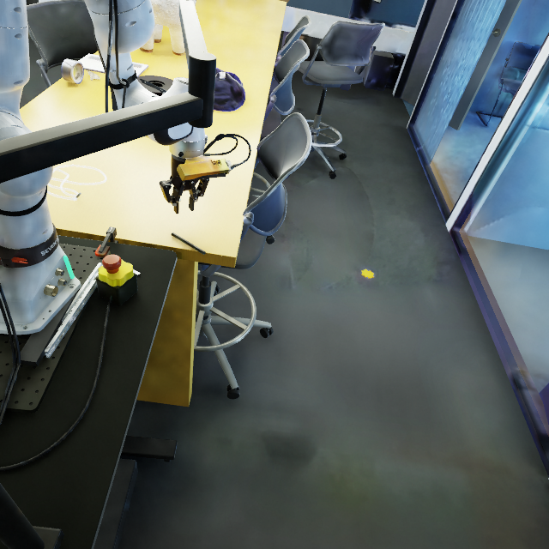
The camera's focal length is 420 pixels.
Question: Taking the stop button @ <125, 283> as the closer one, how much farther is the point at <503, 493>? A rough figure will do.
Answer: 3 feet behind.

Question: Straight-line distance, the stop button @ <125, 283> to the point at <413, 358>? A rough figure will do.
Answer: Somewhere around 6 feet.

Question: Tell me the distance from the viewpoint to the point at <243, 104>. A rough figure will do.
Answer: Roughly 6 feet from the viewpoint.

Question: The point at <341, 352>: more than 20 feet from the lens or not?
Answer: no

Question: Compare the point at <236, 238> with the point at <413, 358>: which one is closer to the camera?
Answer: The point at <236, 238>.

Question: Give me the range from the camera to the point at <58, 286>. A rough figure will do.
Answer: It's 3 feet away.

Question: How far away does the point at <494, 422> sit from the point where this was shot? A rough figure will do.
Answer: It's about 7 feet away.

